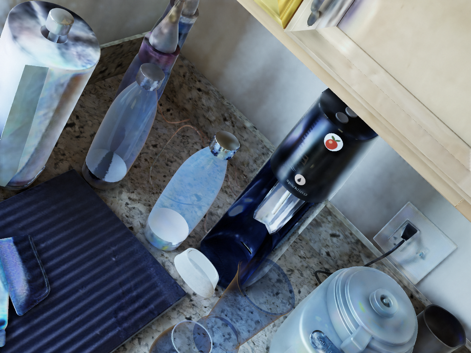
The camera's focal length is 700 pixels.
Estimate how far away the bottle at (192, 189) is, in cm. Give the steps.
Real span ≈ 8.2 cm
Endpoints: (173, 176), (212, 203)
Apparent span = sqrt((212 - 173)^2 + (203 - 176)^2) = 47 px
Depth = focal length * real span / apparent span = 700 * 8.2 / 47 = 122.1 cm
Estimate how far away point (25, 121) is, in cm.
108.5
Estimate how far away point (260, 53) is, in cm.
141.1
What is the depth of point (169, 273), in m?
1.257
